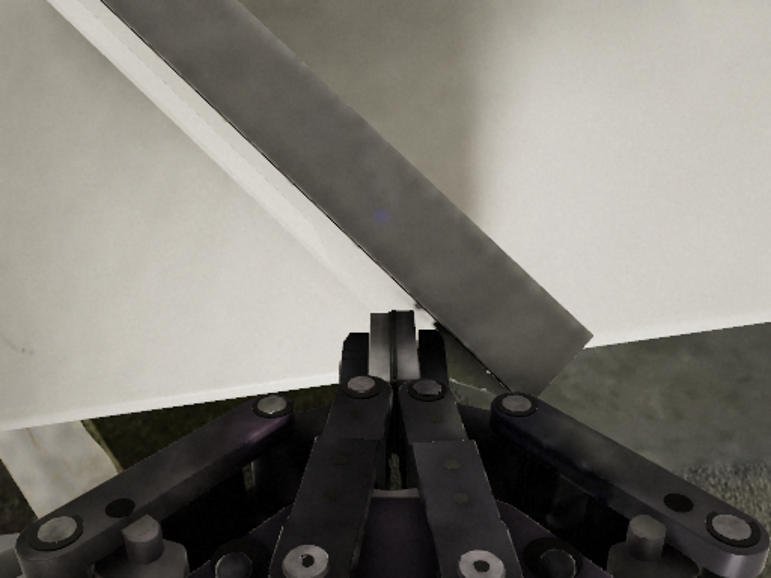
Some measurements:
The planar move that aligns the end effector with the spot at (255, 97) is 0.034 m left and 0.066 m up.
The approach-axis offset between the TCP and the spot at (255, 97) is 0.006 m.
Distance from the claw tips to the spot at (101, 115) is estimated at 0.312 m.
